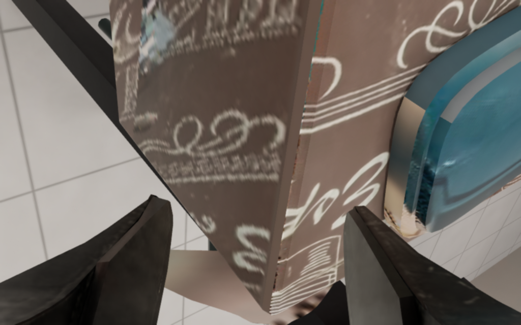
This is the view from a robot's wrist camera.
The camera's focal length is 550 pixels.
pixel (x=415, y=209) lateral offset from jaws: right: 7.5 cm
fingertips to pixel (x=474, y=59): 13.3 cm
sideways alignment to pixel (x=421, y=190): right: 7.5 cm
